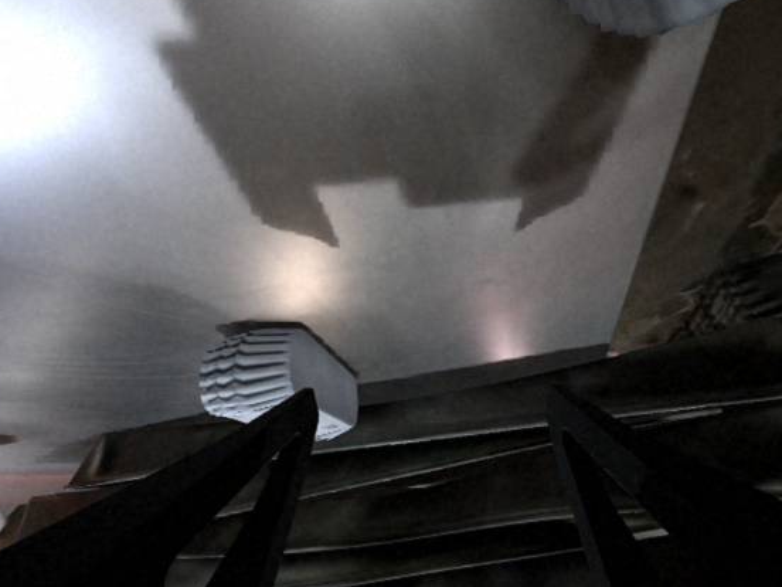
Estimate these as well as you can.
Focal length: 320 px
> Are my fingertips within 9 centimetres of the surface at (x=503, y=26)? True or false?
false
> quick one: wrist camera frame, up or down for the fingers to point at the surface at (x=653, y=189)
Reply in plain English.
From the wrist cam's viewpoint, getting the tool on the surface at (x=653, y=189) means going up.
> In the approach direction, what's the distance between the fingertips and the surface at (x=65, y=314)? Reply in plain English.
Along where the gripper points, the separation between its tips and the surface at (x=65, y=314) is 7.4 centimetres.
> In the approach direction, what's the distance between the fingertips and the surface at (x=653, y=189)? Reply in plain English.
Along the gripper's pointing direction, the surface at (x=653, y=189) lies ahead of the fingertips by 6.2 centimetres.
